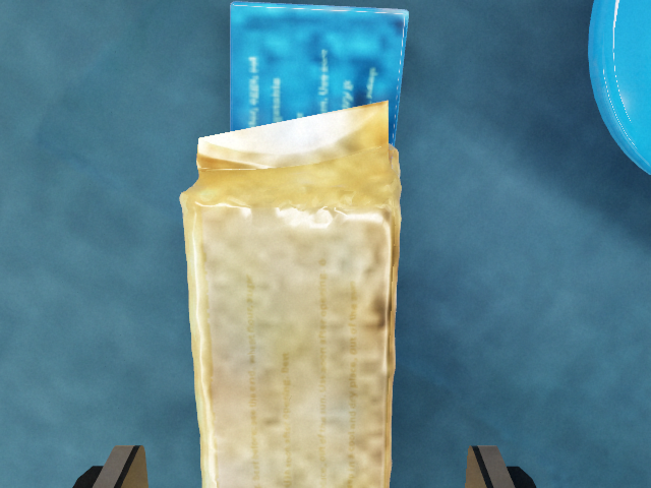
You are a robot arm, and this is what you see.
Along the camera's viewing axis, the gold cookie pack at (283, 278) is 16.6 centimetres out.
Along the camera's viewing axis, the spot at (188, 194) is 16.3 centimetres out.
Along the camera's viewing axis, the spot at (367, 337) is 17.1 centimetres out.
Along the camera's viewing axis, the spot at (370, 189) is 16.6 centimetres out.
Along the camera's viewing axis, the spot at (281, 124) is 17.5 centimetres out.
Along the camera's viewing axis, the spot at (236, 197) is 16.1 centimetres out.
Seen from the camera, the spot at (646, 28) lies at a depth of 13.7 centimetres.
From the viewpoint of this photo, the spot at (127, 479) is 15.6 centimetres away.
